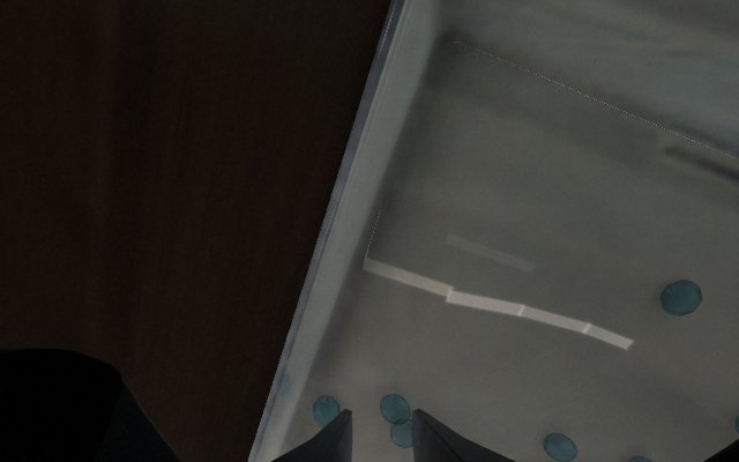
[INFO] the blue clear bead near (x=398, y=407) observed depth (inches): 4.7
[INFO] foreground pick, the surface at (x=281, y=338) vs the surface at (x=305, y=447): surface at (x=305, y=447)
[INFO] the surface at (x=479, y=387) or the surface at (x=619, y=14) nearer camera: surface at (x=619, y=14)
[INFO] line length the surface at (x=244, y=6) to the blue clear bead near (x=398, y=407) (inches): 4.9
[INFO] the surface at (x=640, y=151) depth from viewpoint (inches): 3.5
